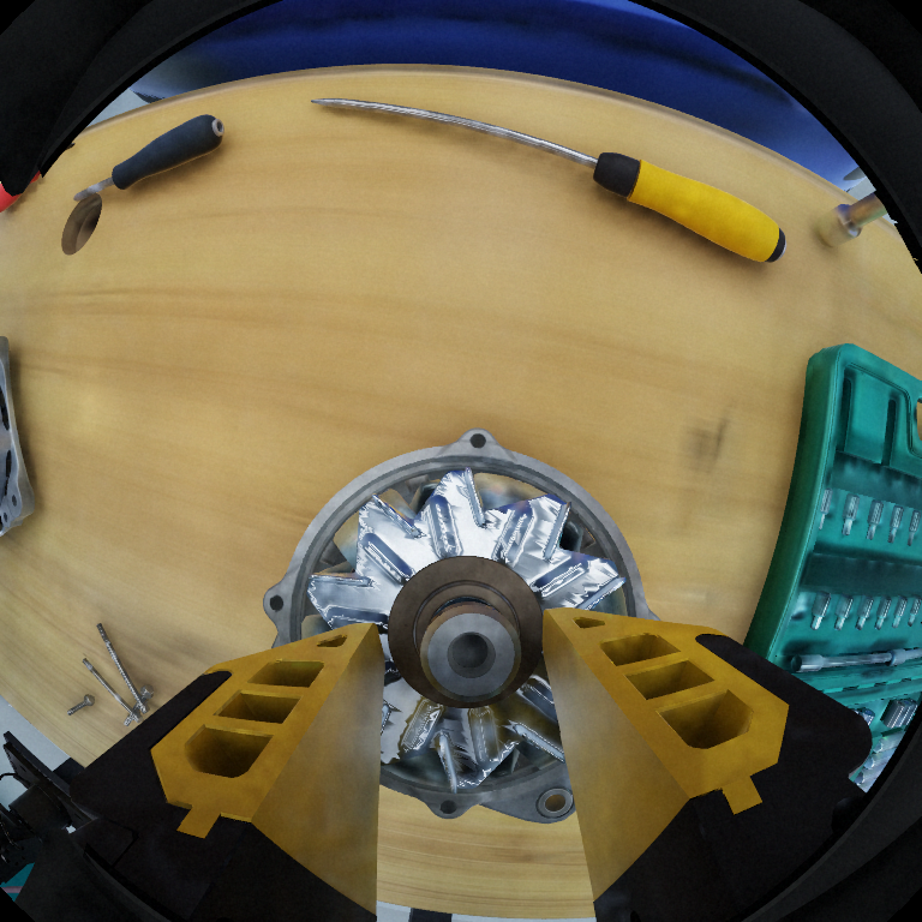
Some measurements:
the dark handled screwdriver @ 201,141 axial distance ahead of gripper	7 in
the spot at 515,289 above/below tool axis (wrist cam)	3 in up
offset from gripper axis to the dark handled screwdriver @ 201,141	6 in to the left, then 7 in up
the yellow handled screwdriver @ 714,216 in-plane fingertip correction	5 in to the right, then 5 in up
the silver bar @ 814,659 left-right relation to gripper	right
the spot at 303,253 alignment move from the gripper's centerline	3 in to the left, then 4 in up
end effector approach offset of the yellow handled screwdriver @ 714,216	4 in
